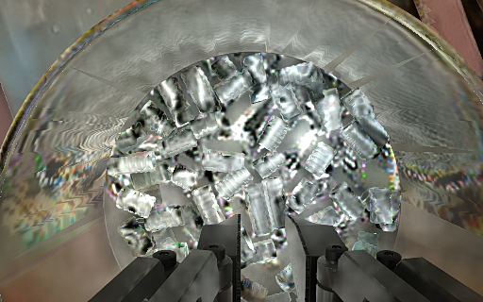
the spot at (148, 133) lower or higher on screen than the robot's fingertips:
higher
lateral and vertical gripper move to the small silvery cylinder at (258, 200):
left: 0.001 m, then up: 0.005 m
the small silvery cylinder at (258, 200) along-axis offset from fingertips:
0.012 m
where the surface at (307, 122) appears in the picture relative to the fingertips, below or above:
above
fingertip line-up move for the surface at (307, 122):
right: 0.022 m, then up: 0.039 m
